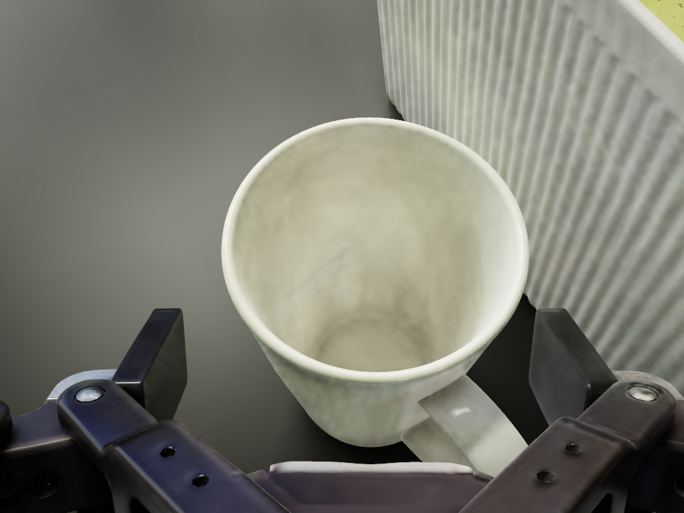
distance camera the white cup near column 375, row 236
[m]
0.249

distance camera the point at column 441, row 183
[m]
0.212

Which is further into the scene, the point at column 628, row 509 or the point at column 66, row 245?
point at column 66, row 245

